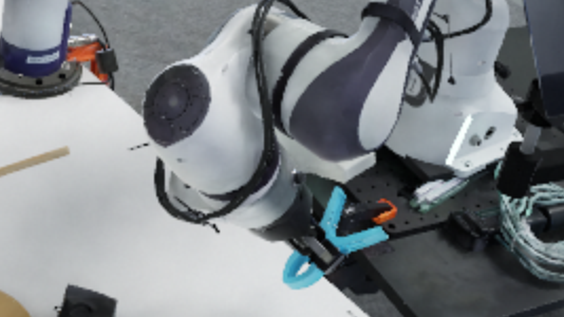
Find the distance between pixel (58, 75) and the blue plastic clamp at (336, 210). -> 21.3 inches
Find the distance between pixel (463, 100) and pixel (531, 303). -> 10.9 inches
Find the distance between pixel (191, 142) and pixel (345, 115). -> 5.0 inches
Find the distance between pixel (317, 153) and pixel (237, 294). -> 16.1 inches
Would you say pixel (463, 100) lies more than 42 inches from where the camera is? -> yep
